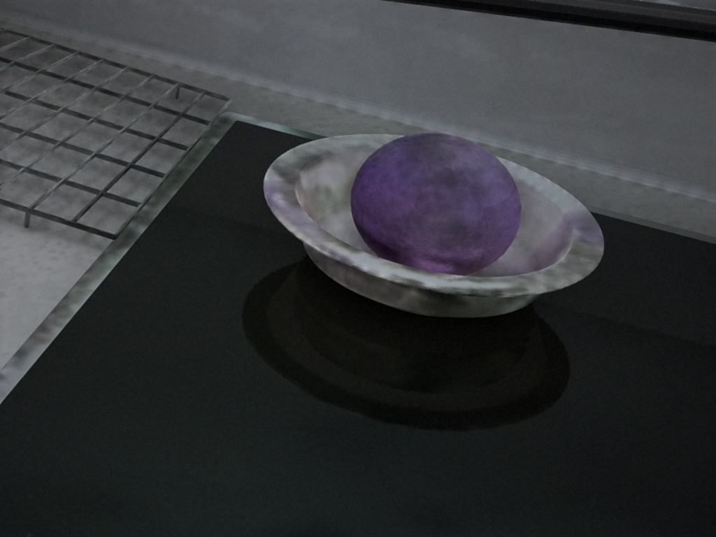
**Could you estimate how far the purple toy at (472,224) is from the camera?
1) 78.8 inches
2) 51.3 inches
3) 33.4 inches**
3)

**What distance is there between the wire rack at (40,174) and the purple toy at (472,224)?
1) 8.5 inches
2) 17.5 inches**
1)

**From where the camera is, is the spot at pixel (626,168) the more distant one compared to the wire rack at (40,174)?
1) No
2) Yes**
2)

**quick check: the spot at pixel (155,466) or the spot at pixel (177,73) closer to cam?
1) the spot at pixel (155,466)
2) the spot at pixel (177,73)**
1)

